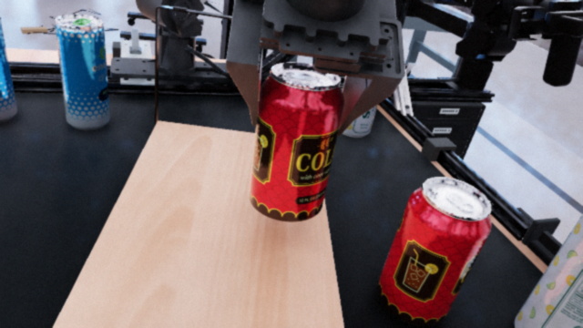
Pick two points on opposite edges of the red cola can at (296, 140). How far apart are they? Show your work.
True span ≈ 12.9 cm
Edges: (288, 222), (305, 63)
Apparent span = √((305 - 288)² + (222 - 63)²) = 160 px
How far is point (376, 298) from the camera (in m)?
0.407
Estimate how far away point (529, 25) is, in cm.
68.0
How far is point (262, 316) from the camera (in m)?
0.318
